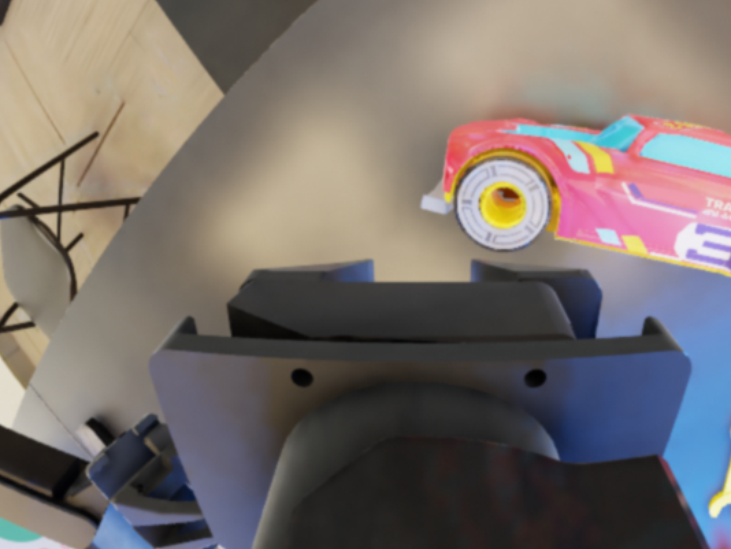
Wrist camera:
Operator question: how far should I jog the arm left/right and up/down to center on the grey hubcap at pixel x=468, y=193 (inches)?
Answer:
right: 0.8 inches and up: 0.9 inches
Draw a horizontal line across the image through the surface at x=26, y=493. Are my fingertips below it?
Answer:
no
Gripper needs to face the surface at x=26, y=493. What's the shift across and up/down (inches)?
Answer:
left: 12.3 inches and down: 8.3 inches
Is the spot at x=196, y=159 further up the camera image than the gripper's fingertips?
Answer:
yes
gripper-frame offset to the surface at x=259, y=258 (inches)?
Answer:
left: 5.2 inches, down: 3.0 inches and forward: 7.4 inches
